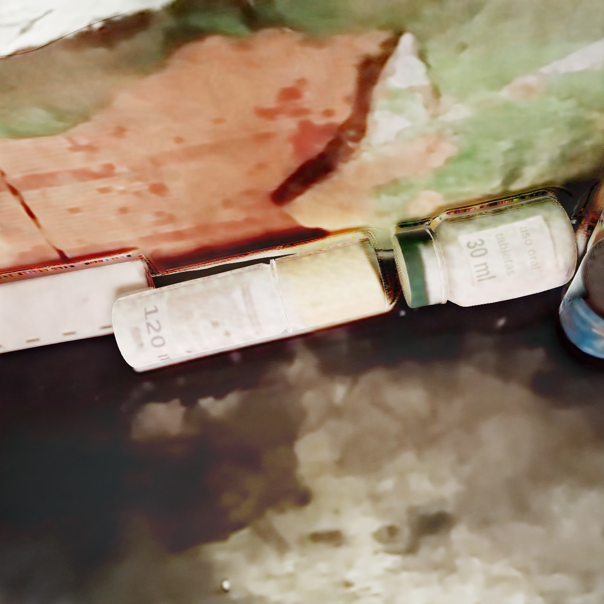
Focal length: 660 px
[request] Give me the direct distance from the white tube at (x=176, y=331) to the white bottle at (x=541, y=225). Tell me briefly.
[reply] Roughly 20.8 centimeters in a straight line.
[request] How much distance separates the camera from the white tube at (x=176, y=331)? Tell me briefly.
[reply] Roughly 37.4 centimeters.
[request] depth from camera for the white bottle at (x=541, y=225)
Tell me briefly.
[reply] I'd say 34.9 centimeters.
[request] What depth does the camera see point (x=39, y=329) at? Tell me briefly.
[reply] 41.3 centimeters from the camera.
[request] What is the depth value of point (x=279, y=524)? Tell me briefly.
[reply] The depth is 35.1 centimeters.
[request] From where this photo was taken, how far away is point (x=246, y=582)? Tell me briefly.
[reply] Depth: 34.0 centimeters.
